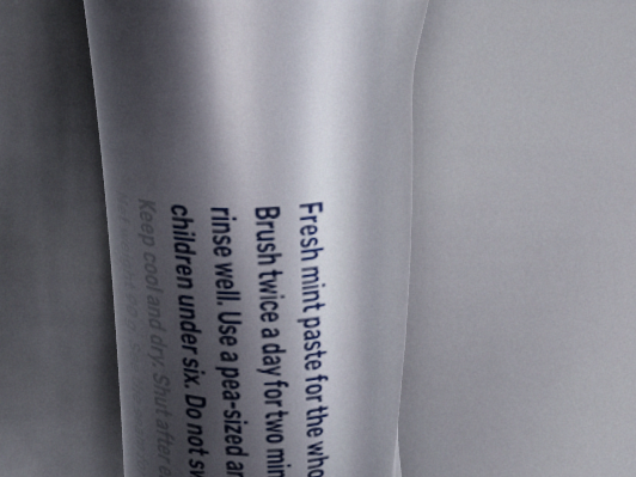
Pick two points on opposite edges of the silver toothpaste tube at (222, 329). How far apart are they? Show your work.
True size ≈ 3.2 cm
Edge pixels: (116, 329), (406, 329)
Size in pixels = 406 − 116 = 290 px
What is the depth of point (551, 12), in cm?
16.7
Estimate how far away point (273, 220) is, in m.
0.15
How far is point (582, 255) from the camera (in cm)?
18.3
